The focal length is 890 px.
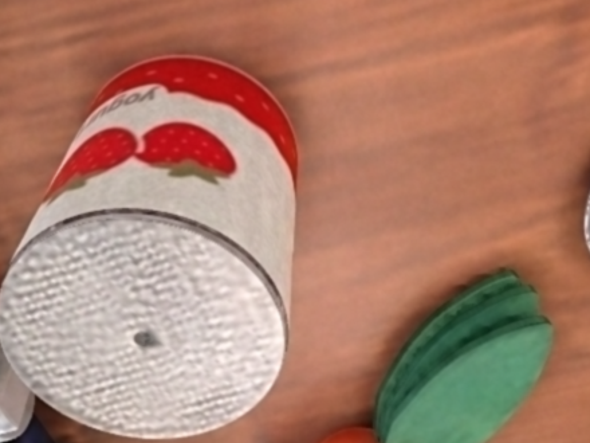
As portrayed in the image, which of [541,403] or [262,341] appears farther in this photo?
[541,403]

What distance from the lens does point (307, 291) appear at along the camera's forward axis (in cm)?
21.0

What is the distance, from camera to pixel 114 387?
0.477ft

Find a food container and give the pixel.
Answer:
[109,285]

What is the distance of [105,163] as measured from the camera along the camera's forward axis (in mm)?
143

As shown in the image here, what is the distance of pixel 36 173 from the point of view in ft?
0.640

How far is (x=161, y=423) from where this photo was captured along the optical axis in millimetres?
150

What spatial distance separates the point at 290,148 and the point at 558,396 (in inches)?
4.08

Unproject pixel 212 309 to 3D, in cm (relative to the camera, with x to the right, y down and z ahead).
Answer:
(-1.2, 1.3, 13.6)

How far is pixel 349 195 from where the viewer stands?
19.5cm

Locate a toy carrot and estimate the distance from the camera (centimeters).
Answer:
[467, 361], 19.7 centimeters

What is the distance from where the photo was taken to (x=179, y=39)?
17.8cm

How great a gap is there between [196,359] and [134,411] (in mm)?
16

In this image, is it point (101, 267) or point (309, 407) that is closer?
point (101, 267)

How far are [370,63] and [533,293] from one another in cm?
6.3

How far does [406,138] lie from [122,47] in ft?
0.198

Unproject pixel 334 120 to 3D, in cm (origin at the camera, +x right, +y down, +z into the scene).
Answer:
(0.8, -2.1, 18.6)

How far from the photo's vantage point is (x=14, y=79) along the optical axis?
0.184 m

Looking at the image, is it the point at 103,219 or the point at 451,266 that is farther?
the point at 451,266
